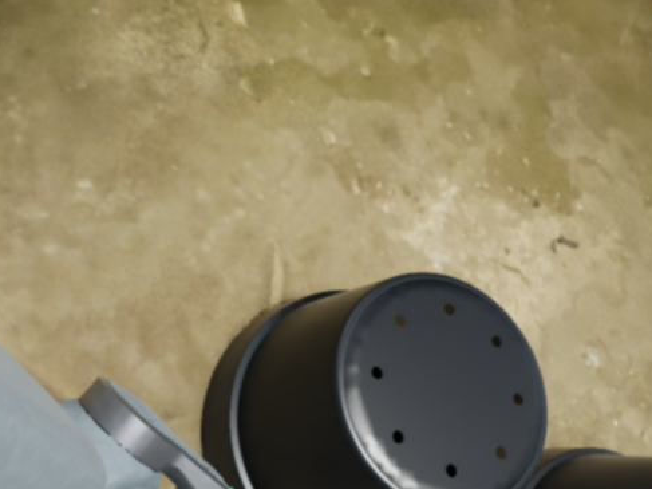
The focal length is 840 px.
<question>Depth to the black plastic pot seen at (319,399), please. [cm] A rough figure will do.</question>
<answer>50</answer>
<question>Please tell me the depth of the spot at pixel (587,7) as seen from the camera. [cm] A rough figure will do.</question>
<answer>99</answer>
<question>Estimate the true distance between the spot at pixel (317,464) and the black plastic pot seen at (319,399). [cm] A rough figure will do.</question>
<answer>4</answer>
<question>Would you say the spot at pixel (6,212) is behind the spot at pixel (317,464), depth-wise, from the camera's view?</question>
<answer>yes</answer>
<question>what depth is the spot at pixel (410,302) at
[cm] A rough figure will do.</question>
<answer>53</answer>
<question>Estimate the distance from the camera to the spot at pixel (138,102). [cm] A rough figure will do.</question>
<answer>69</answer>
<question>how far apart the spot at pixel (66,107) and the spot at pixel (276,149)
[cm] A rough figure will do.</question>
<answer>17</answer>
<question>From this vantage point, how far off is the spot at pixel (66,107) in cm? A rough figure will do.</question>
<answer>66</answer>
